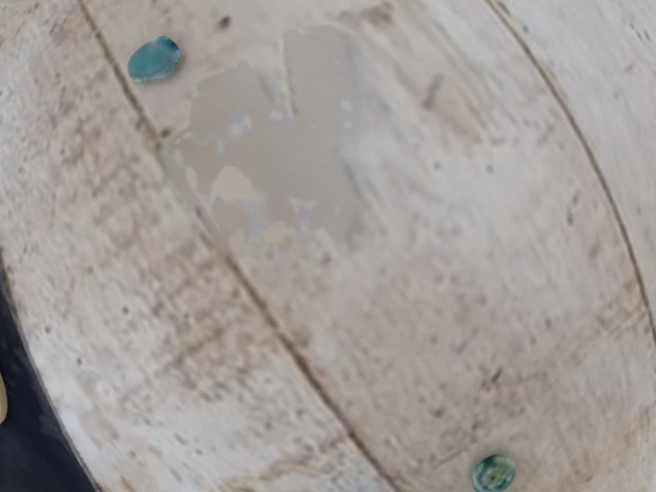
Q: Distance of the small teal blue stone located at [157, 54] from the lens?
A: Roughly 0.091 m
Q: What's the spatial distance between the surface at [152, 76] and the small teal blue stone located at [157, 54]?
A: Roughly 0.007 m
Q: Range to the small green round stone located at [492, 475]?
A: Roughly 0.094 m
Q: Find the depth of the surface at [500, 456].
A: Roughly 0.095 m
